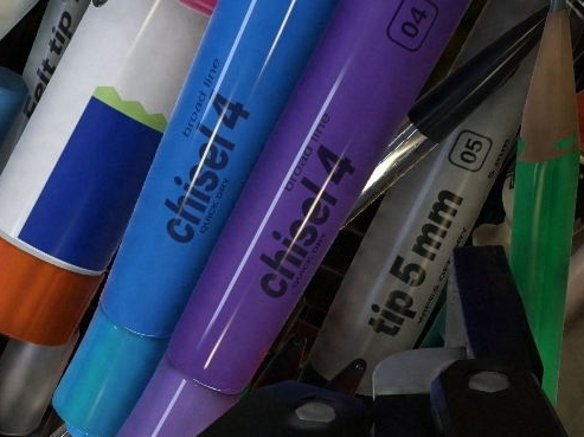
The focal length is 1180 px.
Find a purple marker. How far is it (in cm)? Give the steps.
Pixel: (321, 174)
Endpoints: (263, 150), (355, 203)
Span in the image = sqrt((355 - 263)**2 + (203 - 150)**2) = 106 px
Actual span ~ 1.8 cm
Depth = focal length * actual span / span in the image = 1180 * 1.8 / 106 = 20.0 cm
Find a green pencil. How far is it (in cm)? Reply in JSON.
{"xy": [558, 141], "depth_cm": 15.9}
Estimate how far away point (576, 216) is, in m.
0.212
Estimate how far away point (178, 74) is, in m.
0.221
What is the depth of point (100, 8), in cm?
21.8
